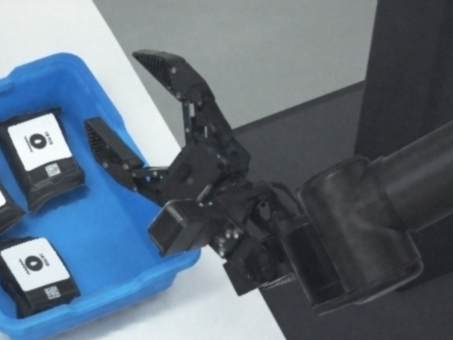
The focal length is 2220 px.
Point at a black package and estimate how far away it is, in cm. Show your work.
Location: (31, 166)
Edge pixels: (10, 170), (69, 146)
Apparent size = √((69 - 10)² + (170 - 146)²) = 64 px
Physical size ≈ 7.1 cm
Depth = focal length · physical size / apparent size = 2220 · 7.1 / 64 = 246.3 cm
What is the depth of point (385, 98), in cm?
279.9
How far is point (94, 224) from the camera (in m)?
2.428
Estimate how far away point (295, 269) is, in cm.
206.9
